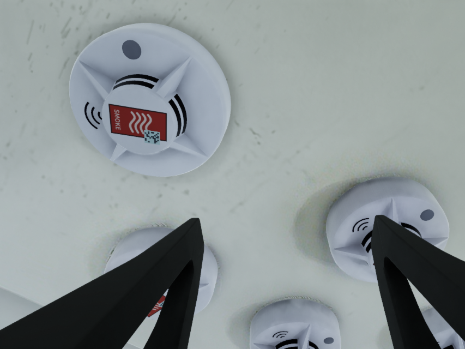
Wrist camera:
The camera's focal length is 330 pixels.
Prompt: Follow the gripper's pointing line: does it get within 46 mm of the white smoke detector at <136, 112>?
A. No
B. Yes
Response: A.

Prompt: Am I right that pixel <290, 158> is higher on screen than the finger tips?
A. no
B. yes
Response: B.

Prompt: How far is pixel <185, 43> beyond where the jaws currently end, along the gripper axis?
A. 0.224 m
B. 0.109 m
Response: B.

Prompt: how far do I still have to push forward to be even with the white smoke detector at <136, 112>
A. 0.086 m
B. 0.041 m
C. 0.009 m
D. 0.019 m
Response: A.

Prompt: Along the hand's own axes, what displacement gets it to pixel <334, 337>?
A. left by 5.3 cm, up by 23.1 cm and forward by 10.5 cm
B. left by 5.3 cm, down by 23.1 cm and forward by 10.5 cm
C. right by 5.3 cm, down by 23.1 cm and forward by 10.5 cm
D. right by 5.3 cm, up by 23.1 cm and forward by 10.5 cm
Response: C.

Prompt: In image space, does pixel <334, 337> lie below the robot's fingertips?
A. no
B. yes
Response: B.

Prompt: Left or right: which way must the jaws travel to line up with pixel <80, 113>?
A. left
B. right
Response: A.

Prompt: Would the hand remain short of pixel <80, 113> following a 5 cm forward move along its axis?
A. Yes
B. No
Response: A.

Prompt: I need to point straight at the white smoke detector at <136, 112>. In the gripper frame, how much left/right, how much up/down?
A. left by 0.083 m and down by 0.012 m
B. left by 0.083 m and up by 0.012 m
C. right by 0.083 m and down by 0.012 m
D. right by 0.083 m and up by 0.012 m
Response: B.

